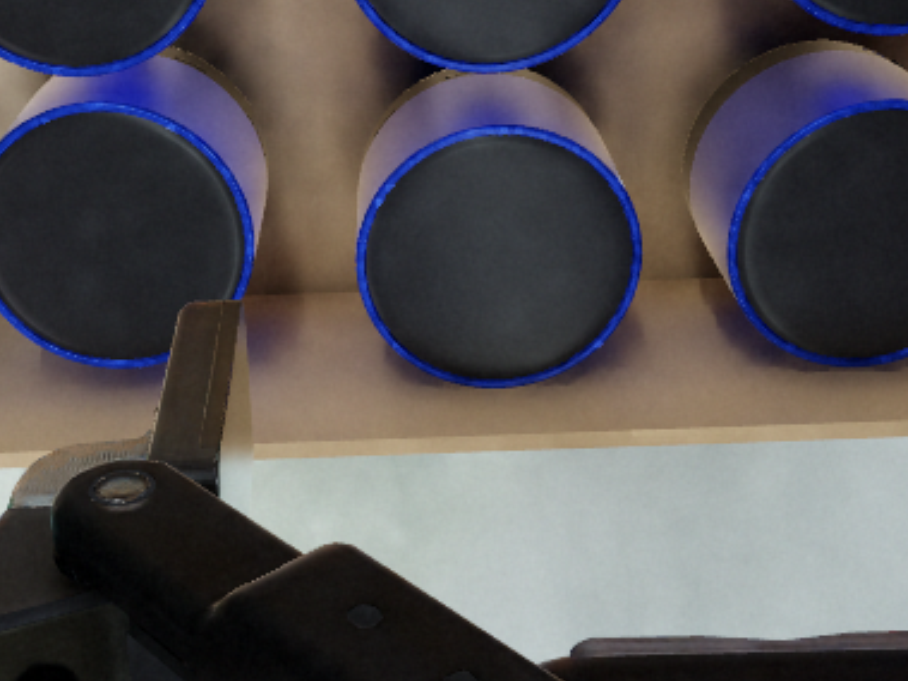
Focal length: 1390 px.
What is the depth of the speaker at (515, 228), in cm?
28.6
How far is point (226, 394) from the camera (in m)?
0.131
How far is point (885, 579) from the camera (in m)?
0.395
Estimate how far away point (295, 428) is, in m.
0.288
